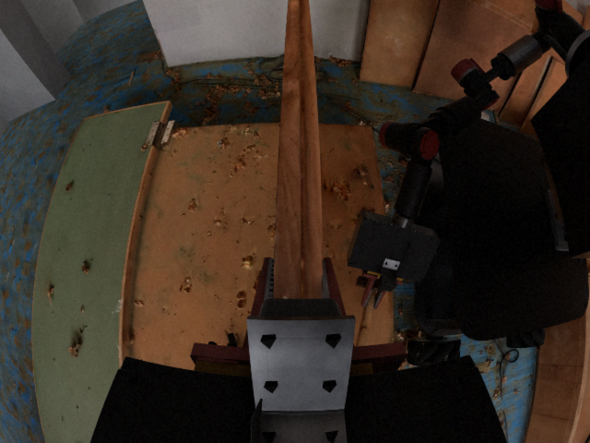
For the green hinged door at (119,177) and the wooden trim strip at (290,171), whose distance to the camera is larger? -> green hinged door
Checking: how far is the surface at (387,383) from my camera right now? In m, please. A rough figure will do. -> 0.07
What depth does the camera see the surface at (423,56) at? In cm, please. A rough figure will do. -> 80
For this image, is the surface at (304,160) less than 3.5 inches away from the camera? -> nope
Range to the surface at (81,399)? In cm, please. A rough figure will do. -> 38
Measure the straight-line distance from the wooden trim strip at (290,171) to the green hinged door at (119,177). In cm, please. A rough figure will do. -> 67
